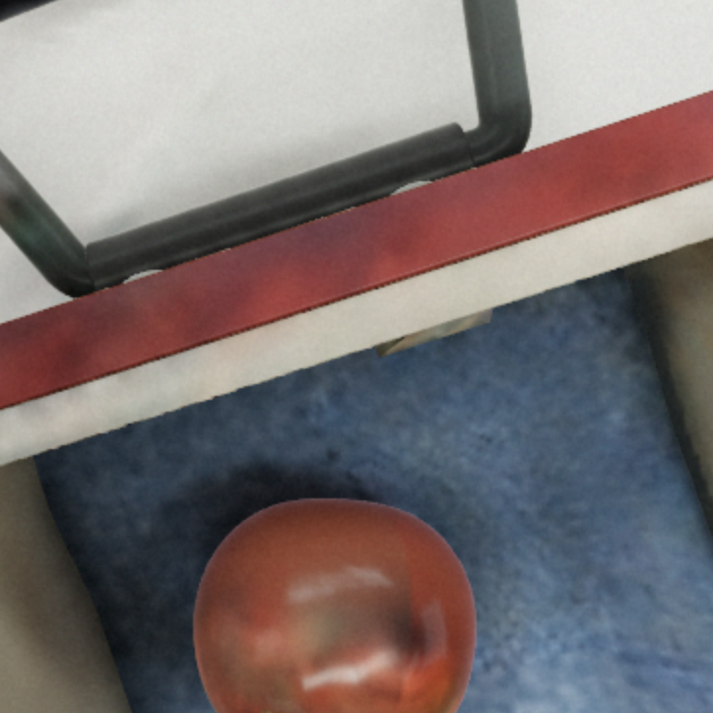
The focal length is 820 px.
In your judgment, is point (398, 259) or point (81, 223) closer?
point (398, 259)

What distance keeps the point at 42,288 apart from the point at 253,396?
0.230 feet

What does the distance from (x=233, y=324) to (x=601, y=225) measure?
0.134ft

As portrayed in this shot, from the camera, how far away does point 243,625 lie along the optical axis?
10.5 cm

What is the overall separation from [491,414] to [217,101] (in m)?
0.092

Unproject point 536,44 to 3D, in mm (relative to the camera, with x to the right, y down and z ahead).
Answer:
(37, -65, 176)

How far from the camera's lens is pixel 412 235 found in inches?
3.51

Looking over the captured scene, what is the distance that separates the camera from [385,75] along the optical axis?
176 mm

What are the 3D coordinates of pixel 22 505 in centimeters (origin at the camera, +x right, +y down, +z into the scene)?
(-5.2, 2.3, 12.4)

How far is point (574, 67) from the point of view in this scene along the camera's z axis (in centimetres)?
17.7

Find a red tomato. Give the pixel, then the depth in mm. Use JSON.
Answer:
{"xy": [324, 635], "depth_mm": 102}

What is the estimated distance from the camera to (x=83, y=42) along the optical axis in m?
0.174

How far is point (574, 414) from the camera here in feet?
0.432

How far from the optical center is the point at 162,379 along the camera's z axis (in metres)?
0.090

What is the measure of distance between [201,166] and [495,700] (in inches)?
4.71

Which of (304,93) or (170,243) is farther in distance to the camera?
(304,93)

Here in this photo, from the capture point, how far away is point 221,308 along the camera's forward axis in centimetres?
8.9

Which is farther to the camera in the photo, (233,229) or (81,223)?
(81,223)
